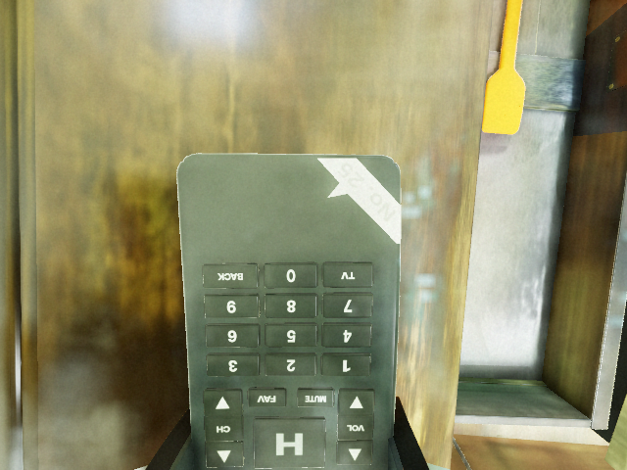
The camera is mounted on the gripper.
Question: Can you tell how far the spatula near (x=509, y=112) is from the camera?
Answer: approx. 41.5 cm

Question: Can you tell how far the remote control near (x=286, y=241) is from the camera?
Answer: approx. 7.4 cm

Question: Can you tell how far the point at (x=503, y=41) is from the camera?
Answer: approx. 41.7 cm

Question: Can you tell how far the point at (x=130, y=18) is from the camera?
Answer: approx. 9.2 cm

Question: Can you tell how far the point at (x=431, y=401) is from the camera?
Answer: approx. 27.9 cm

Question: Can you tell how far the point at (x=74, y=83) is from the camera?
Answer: approx. 8.5 cm

